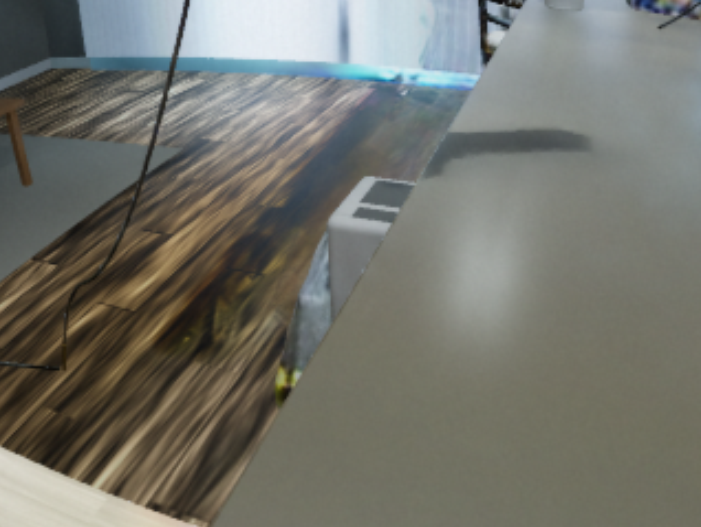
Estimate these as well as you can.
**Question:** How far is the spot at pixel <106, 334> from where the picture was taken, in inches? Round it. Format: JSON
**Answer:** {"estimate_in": 70}

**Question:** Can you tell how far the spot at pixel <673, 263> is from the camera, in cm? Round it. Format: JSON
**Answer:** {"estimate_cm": 35}

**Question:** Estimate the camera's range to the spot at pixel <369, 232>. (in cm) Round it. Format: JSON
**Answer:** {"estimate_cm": 106}

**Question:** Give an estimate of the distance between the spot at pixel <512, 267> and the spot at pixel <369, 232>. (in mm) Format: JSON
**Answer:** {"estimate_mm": 712}

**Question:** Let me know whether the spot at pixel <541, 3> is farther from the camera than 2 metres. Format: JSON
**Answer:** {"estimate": false}

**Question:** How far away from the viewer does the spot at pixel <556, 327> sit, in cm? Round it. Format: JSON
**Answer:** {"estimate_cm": 30}

